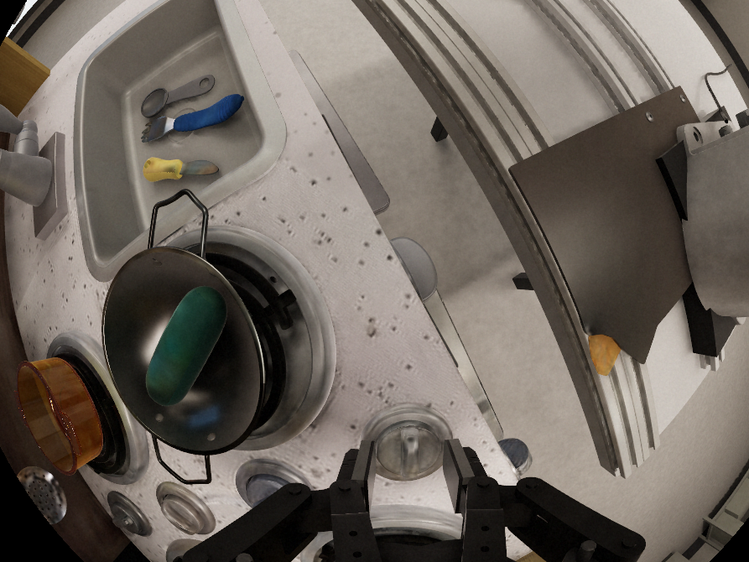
Is the target, the grey spoon, left or right of where the fingers are? Answer: left
How much lateral travel brings the tool tip in line with the yellow handled knife at (159, 169) in cm? Answer: left: 21.3 centimetres
What's the approach distance from the fingertips to the grey spoon in cm? Answer: 7.3 centimetres
Along the approach axis only, how far from the fingertips to the stove knob at (414, 454) in cm? Answer: 0.7 centimetres
how far to the blue handled utensil at (198, 121) from the fingertips
Answer in cm. Answer: 30.3 centimetres
up or down in the picture so the gripper points at the grey spoon Answer: up
